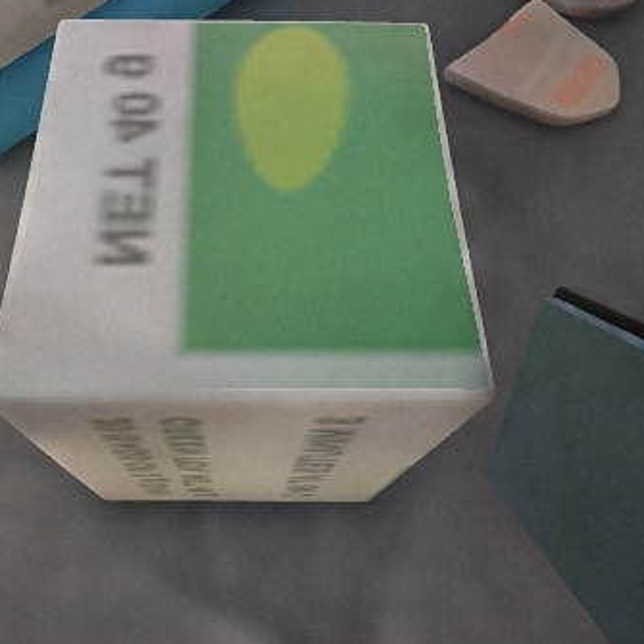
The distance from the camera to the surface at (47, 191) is 8.5 centimeters.
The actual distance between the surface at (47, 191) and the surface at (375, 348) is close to 6.2 centimeters.
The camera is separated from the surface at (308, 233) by 8.8 centimeters.
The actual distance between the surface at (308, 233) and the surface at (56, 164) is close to 4.6 centimeters.
